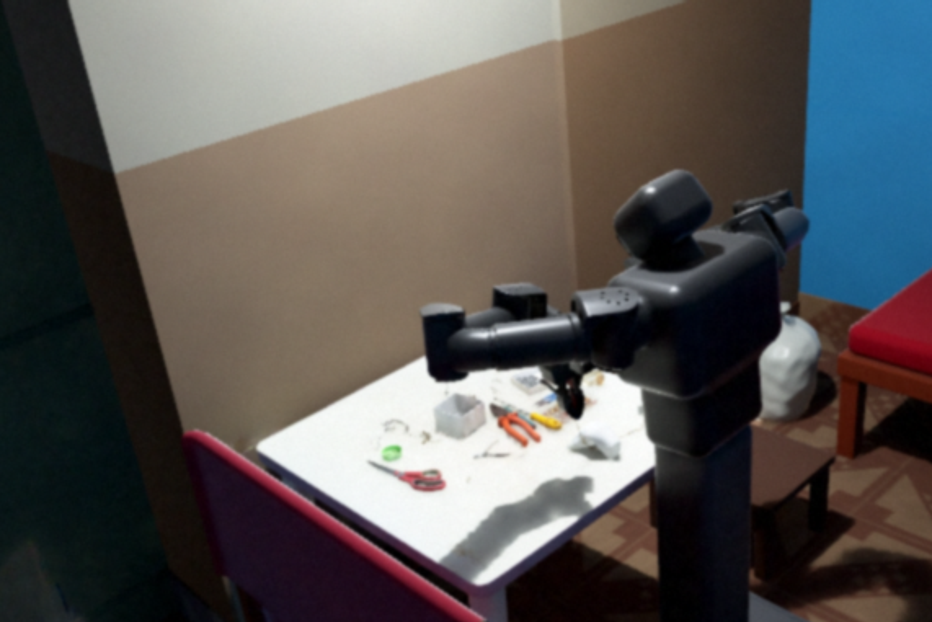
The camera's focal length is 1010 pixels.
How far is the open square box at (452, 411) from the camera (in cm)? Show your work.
Actual span ≈ 13.3 cm
Endpoints: (434, 406), (486, 423)
Span in the image = √((486 − 434)² + (423 − 406)²) = 55 px
Distance = focal length × actual span ÷ span in the image = 1010 × 13.3 ÷ 55 = 244.2 cm
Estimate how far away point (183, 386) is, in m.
2.390
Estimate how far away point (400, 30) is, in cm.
250.8
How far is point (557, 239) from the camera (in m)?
3.080
